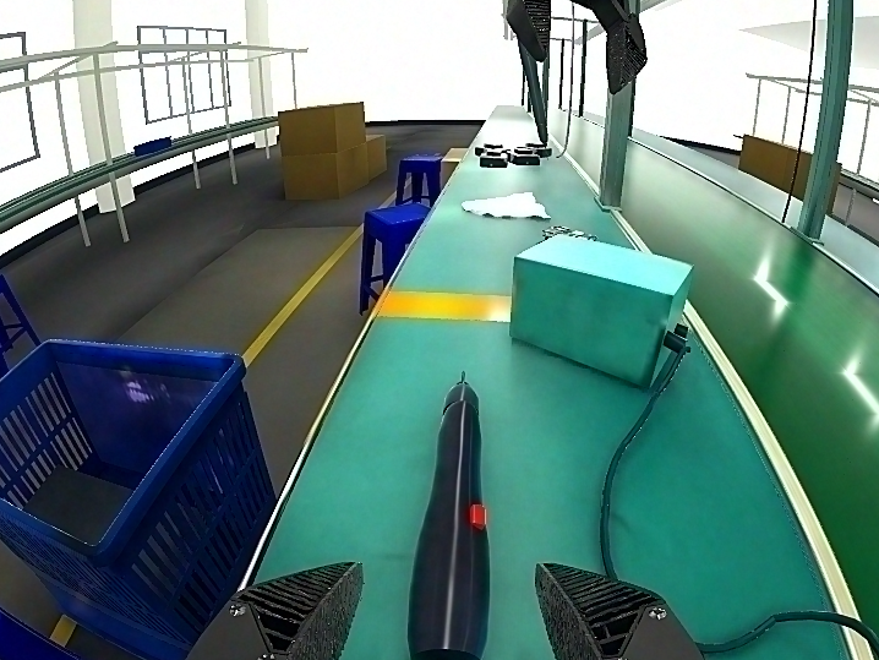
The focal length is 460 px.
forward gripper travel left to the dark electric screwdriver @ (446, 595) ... 1.3 inches
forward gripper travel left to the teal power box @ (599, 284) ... 8.7 inches
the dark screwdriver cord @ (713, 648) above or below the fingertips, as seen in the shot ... below
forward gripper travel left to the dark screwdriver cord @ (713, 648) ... 1.1 inches
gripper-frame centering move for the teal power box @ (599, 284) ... right 4.8 inches; up 5.2 inches
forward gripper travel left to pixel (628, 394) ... 9.1 inches
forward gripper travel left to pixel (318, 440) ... 7.2 inches
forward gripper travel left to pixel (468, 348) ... 11.6 inches
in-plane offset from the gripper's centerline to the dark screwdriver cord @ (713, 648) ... right 5.6 inches; down 3.2 inches
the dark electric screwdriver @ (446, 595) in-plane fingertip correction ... left 0.1 inches; down 1.3 inches
